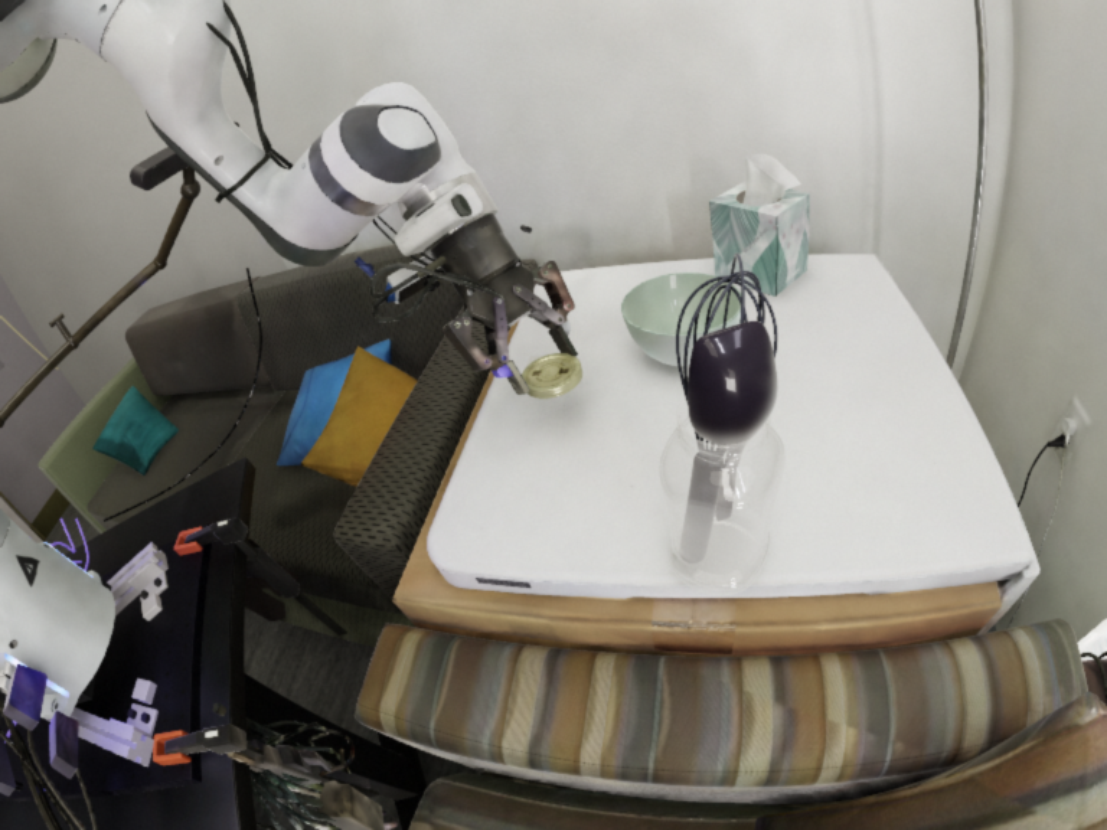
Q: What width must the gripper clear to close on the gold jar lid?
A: 5.8 cm
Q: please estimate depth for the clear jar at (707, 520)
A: 31.2 cm
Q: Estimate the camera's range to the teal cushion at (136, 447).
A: 118.4 cm
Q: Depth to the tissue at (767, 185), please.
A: 61.6 cm
